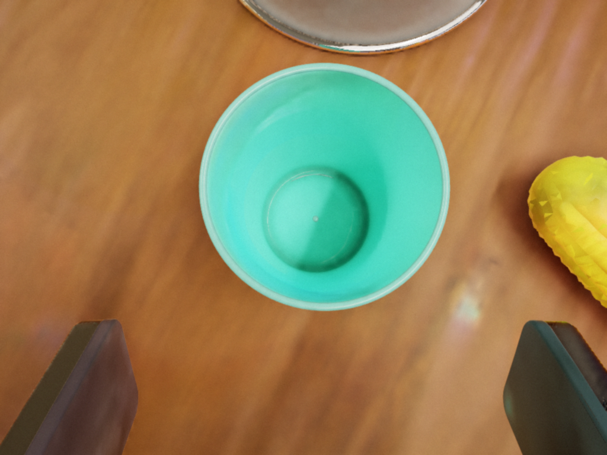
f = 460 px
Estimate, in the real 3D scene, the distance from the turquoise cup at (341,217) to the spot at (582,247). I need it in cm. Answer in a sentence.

Taking depth into account, the turquoise cup at (341,217) and the spot at (582,247) are 7.2 centimetres apart.

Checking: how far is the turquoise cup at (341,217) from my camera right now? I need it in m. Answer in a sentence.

The turquoise cup at (341,217) appears at a camera distance of 0.155 metres.

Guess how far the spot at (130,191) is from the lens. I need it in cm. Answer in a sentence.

The spot at (130,191) has a depth from the camera of 15.9 centimetres.

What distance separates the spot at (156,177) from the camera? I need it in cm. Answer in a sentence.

Looking through the camera, the spot at (156,177) is about 15.9 centimetres away.

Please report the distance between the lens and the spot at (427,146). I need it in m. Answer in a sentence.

Seen from the camera, the spot at (427,146) lies at a depth of 0.096 metres.

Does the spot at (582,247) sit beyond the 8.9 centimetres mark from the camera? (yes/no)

Yes

